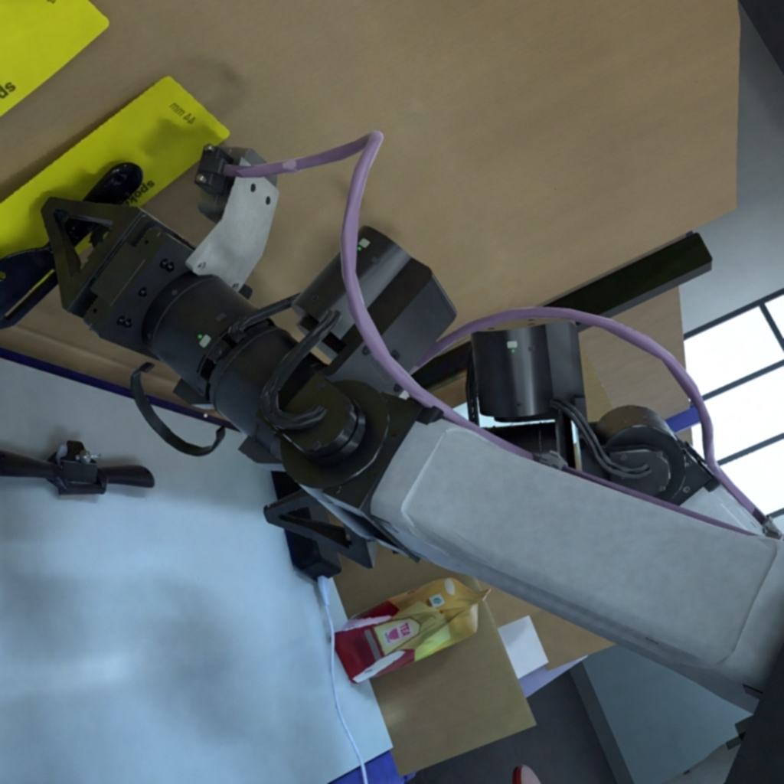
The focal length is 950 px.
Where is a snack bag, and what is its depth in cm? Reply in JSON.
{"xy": [392, 630], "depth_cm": 103.8}
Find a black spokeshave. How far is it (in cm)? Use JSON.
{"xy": [88, 479], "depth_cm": 73.2}
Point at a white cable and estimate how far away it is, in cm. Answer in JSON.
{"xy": [362, 765], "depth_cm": 97.9}
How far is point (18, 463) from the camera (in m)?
0.648
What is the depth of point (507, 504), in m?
0.394
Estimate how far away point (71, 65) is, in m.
0.496
